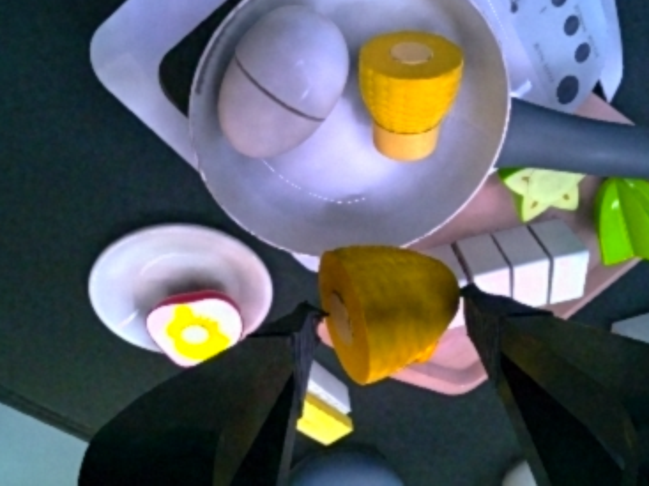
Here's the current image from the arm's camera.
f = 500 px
The white egg at (255, 115) has a depth from the camera of 6.5 inches.
The planar move that aligns the end effector with the white egg at (255, 115) is 1.7 inches to the left and 1.9 inches up.
To be level with the green half star fruit at (641, 209), the gripper must still advance 4.7 inches.
The lateral shift required before the jaws line up with the green half star fruit at (641, 209) is 5.7 inches to the right.
